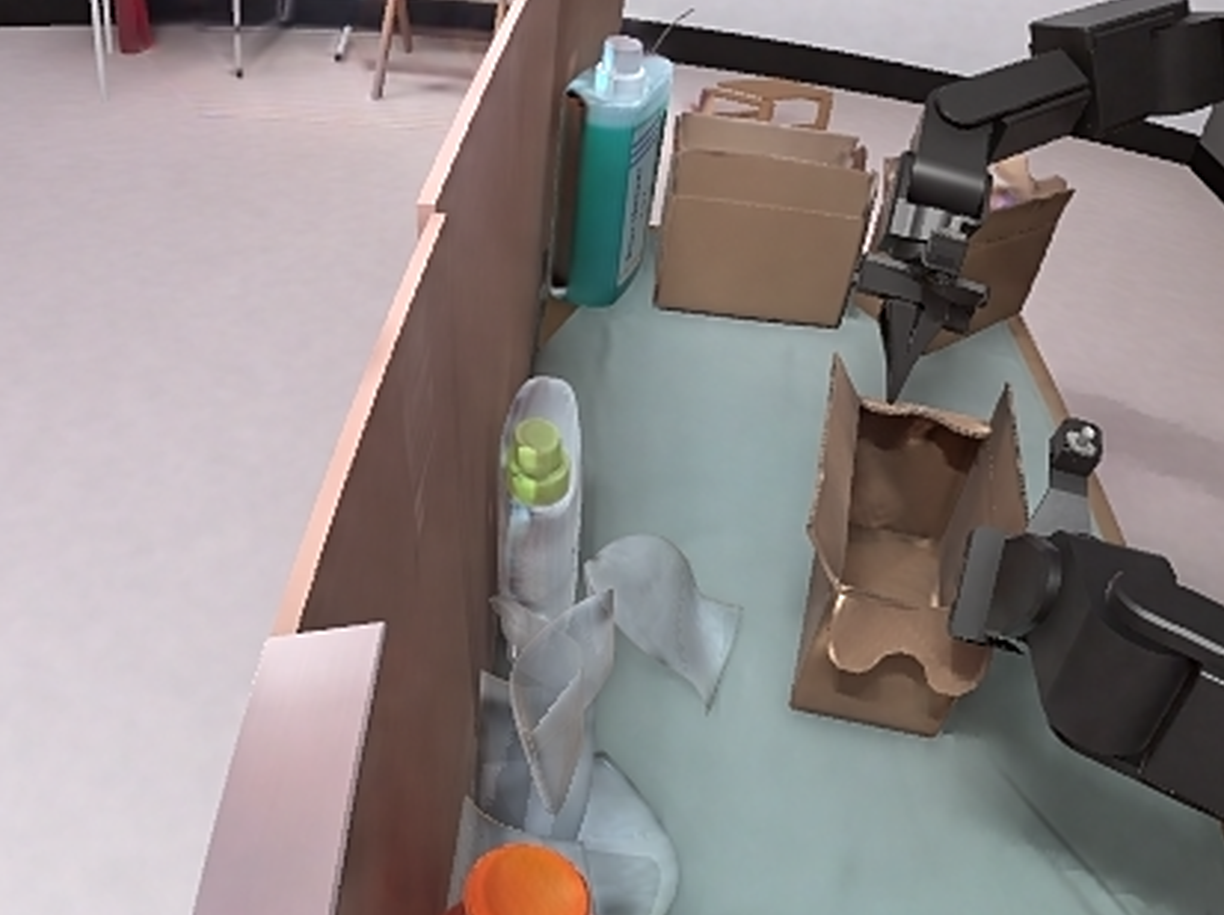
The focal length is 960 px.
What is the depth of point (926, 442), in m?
0.774
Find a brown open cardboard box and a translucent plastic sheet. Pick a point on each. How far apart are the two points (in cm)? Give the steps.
Brown open cardboard box: pixel (890, 617), depth: about 59.6 cm
Translucent plastic sheet: pixel (668, 599), depth: about 69.1 cm
Gap across the image: about 14.8 cm
Depth gap = 69.1 - 59.6 = 9.5 cm
Straight-line distance = sqrt(gap across the image^2 + depth gap^2) = sqrt(14.8^2 + 9.5^2) = 17.6 cm
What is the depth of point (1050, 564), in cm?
43.0
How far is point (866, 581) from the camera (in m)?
0.789
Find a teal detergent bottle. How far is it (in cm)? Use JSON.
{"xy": [597, 164], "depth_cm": 93.6}
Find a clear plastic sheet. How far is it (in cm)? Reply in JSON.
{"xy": [647, 880], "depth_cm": 55.7}
